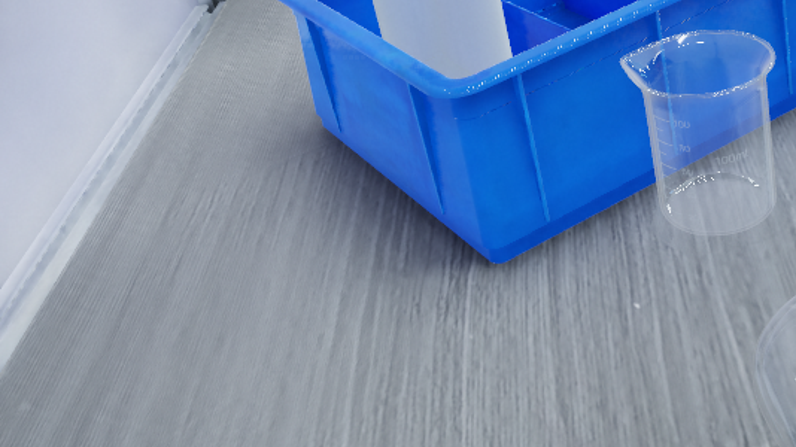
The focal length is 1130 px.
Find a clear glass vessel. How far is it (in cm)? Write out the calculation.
Position in the image: (710, 100)
Edge pixels: (690, 31), (745, 230)
Span in pixels = √((745 − 690)² + (230 − 31)²) = 206 px
Real span ≈ 8.5 cm
Distance = focal length × real span ÷ span in pixels = 1130 × 8.5 ÷ 206 = 46.6 cm
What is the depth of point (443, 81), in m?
0.441
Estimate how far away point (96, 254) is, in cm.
55.0
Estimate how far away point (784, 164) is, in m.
0.502
